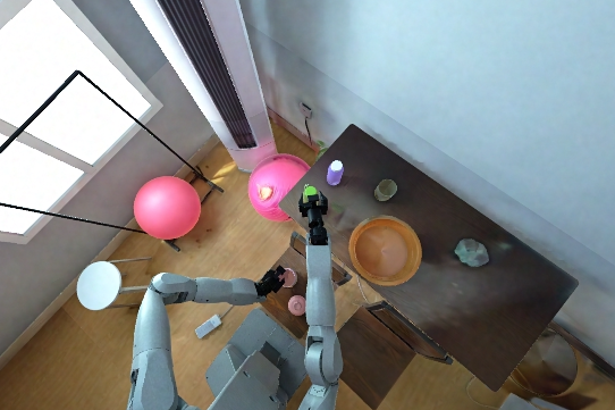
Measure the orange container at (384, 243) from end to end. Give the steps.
Actual size ≈ 29.5 cm
Endpoints: (374, 283), (396, 218)
Size in pixels = √((396 − 374)² + (283 − 218)²) = 69 px
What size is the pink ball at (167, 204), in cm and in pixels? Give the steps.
Actual size ≈ 44.6 cm
Endpoints: (167, 176), (167, 239)
Size in pixels = 239 − 176 = 63 px
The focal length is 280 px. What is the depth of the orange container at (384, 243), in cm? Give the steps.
Distance = focal length × actual size / size in pixels = 280 × 29.5 / 69 = 119.7 cm
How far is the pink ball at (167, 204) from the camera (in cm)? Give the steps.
Distance = focal length × actual size / size in pixels = 280 × 44.6 / 63 = 198.2 cm
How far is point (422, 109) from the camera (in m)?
1.12
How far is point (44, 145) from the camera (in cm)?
131.4
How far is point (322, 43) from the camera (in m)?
1.24
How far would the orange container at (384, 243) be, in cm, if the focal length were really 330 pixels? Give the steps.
Distance = focal length × actual size / size in pixels = 330 × 29.5 / 69 = 141.1 cm
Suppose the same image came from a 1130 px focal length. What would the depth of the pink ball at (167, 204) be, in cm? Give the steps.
Distance = focal length × actual size / size in pixels = 1130 × 44.6 / 63 = 800.0 cm
